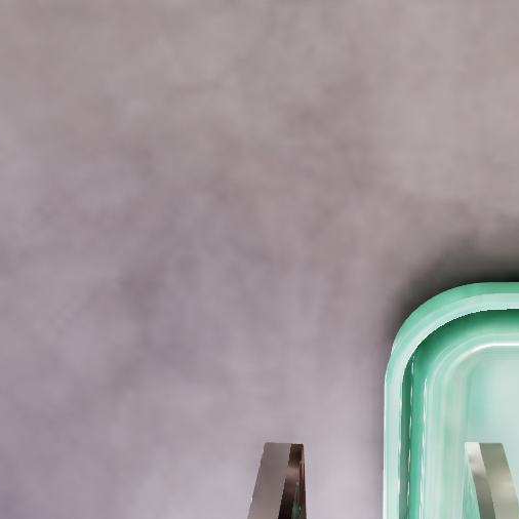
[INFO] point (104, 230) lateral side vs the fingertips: Left.
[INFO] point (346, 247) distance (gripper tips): 4.7 cm.
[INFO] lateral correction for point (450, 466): Right.
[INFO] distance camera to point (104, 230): 15.7 cm.
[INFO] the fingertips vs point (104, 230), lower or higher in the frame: Lower.
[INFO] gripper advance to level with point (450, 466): 1.3 cm.
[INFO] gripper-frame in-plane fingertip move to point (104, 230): Left 5.2 cm, up 4.9 cm.
